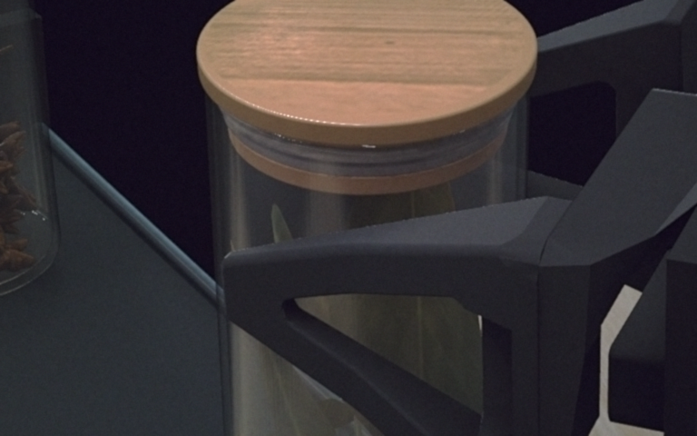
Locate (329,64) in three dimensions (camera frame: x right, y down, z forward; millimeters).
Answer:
(-4, -30, 448)

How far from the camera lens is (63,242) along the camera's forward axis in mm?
744

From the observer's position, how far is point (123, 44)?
2069 mm

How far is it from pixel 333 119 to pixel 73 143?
1.676 m

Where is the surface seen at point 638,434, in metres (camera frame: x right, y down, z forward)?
(0.151, 0.113, 1.189)

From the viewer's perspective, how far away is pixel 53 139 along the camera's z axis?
796 mm

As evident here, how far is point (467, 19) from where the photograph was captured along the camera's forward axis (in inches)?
18.27

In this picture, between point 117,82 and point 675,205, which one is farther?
point 117,82

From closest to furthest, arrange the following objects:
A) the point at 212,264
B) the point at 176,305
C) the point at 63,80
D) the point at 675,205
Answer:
1. the point at 675,205
2. the point at 176,305
3. the point at 63,80
4. the point at 212,264

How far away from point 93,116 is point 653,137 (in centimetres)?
167.9

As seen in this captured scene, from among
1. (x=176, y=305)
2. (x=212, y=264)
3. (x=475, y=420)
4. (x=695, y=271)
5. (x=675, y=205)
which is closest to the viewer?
(x=695, y=271)

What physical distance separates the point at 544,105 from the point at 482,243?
1.942 m

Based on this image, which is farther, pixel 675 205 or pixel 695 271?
pixel 675 205

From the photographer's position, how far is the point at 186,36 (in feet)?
6.911

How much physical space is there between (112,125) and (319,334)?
167.1cm

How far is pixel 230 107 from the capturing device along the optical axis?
0.439 metres

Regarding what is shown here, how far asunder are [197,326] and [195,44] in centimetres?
143.4

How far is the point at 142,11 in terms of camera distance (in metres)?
2.065

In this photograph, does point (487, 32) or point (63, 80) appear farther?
point (63, 80)

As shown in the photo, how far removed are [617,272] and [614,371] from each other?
2.12 inches

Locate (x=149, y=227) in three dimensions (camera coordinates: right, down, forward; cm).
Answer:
(-6.5, 0.3, 74.3)

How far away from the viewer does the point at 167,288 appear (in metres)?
0.718

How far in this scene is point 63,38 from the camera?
202.8 centimetres
